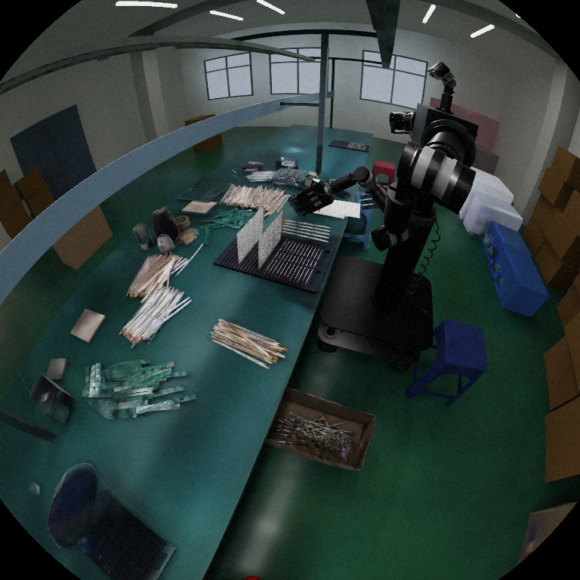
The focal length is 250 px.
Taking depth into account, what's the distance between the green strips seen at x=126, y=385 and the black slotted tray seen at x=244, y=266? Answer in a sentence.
The distance from the green strips seen at x=126, y=385 to the black slotted tray seen at x=244, y=266 is 0.647m.
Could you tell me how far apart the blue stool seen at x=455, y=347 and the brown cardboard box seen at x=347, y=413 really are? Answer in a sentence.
distance from the blue stool seen at x=455, y=347 to the brown cardboard box seen at x=347, y=413 is roughly 0.644m
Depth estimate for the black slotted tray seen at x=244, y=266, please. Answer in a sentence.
From where the picture was taken, the black slotted tray seen at x=244, y=266 is about 1.004m away.
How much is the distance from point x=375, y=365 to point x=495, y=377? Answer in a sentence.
The Euclidean distance from point x=375, y=365 to point x=495, y=377 measures 1.017m.
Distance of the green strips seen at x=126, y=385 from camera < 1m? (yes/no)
yes
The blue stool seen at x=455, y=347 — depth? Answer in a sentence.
The camera is separated from the blue stool seen at x=455, y=347 by 1.048m.
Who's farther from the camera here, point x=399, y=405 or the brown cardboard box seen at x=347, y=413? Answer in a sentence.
Of point x=399, y=405 and the brown cardboard box seen at x=347, y=413, the camera is farther from point x=399, y=405.
